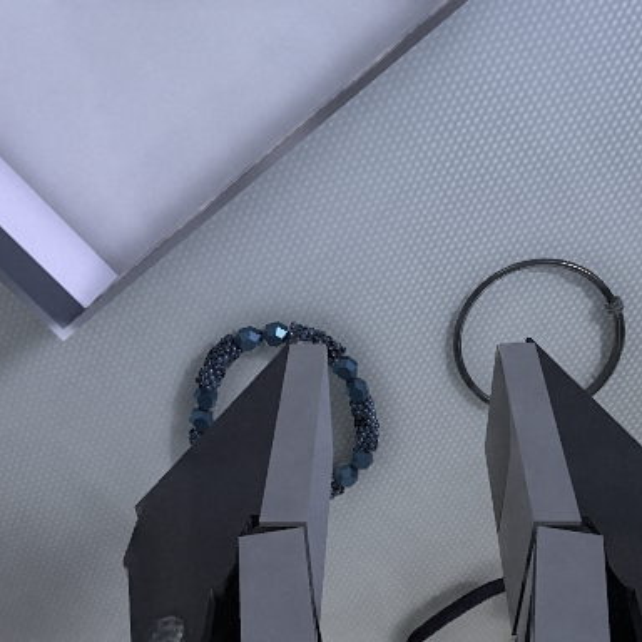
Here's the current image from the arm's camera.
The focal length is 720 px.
[request] Give me the fingertip distance to the black hair tie at pixel <437, 622>. [cm] Answer in a sentence.
[reply] The gap between the jaw tips and the black hair tie at pixel <437, 622> is about 14.4 centimetres.
[request] Report the distance the dark blue bead bracelet at pixel <341, 480> lies ahead of the fingertips along the gripper's heading. [cm] Answer in a sentence.
[reply] Ignoring sideways offset, the dark blue bead bracelet at pixel <341, 480> is ahead of the fingertips along the tool axis by 5.6 centimetres.
[request] Which is closer to the gripper's fingertips, the point at <54, 547> or the point at <547, 76>? Answer in a sentence.
[reply] Of the point at <54, 547> and the point at <547, 76>, the one the claw is nearest to is the point at <547, 76>.
[request] Work out how far left or right the dark blue bead bracelet at pixel <341, 480> is from the claw. [cm] Answer in a sentence.
[reply] Laterally, the dark blue bead bracelet at pixel <341, 480> lies away from the gripper tips by 1.8 centimetres to the left.
[request] Looking at this frame, how far are the fingertips from the point at <213, 64>? [cm] Answer in a sentence.
[reply] Right now, the point at <213, 64> is 10.9 centimetres from the gripper tips.
